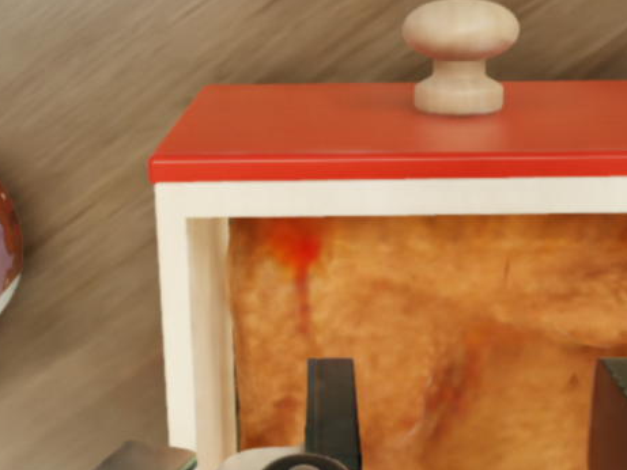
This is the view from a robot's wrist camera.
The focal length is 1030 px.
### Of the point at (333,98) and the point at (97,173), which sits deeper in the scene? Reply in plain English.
The point at (97,173) is the farther one.

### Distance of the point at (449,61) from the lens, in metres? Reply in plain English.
That's 0.205 meters.

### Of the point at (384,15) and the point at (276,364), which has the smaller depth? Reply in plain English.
It's the point at (276,364).

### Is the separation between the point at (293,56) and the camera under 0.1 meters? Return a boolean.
False

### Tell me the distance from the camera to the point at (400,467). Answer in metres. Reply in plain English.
0.222 meters, roughly.

